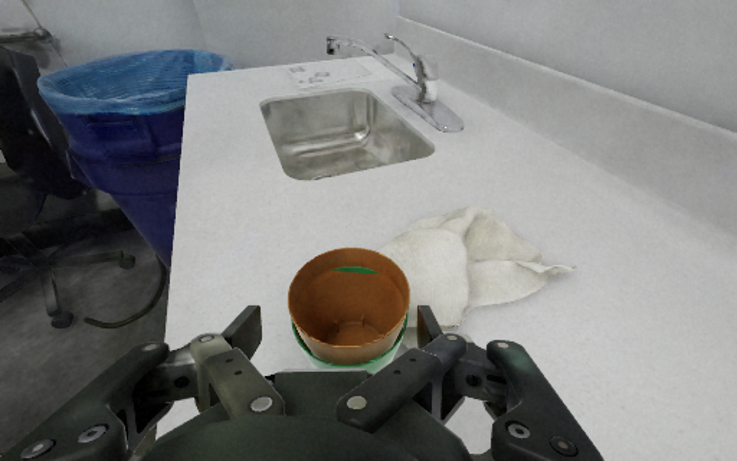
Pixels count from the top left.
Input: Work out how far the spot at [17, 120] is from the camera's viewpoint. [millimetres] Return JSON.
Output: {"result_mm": 957}
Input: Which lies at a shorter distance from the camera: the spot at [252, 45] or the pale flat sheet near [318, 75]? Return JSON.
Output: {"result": "pale flat sheet near [318, 75]"}
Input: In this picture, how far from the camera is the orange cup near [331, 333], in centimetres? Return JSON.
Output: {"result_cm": 26.0}
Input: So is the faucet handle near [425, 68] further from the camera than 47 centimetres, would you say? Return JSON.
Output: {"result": true}
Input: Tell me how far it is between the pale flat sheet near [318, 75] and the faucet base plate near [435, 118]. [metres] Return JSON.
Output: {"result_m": 0.407}
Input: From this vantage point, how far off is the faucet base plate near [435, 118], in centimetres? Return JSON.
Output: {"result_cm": 60.4}
